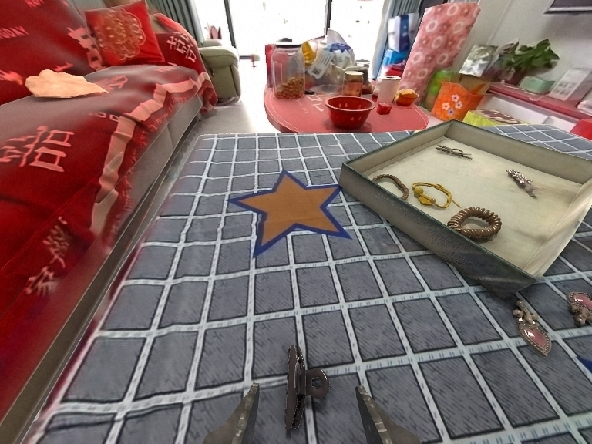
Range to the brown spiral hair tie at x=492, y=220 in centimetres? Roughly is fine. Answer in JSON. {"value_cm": 22}
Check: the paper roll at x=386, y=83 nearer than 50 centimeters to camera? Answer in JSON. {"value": false}
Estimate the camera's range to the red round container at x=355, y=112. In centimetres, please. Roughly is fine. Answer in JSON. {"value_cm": 64}
